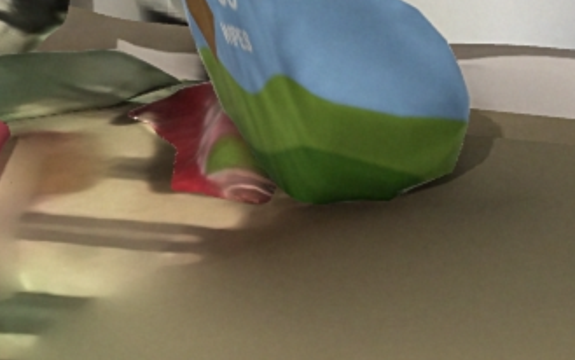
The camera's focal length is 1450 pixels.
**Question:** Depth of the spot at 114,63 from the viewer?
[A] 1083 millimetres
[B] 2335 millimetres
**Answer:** A

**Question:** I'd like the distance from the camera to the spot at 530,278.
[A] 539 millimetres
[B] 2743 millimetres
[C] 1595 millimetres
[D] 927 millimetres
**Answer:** D

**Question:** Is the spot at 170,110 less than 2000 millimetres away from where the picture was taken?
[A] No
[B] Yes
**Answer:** B

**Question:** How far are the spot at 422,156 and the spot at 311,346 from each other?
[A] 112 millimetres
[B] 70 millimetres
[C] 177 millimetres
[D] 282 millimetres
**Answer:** C

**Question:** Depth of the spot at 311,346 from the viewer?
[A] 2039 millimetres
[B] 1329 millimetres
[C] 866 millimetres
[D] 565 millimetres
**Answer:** C

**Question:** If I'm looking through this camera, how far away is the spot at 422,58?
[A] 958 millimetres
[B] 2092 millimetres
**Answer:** A

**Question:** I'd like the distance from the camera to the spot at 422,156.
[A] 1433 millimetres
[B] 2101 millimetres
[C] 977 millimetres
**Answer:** C

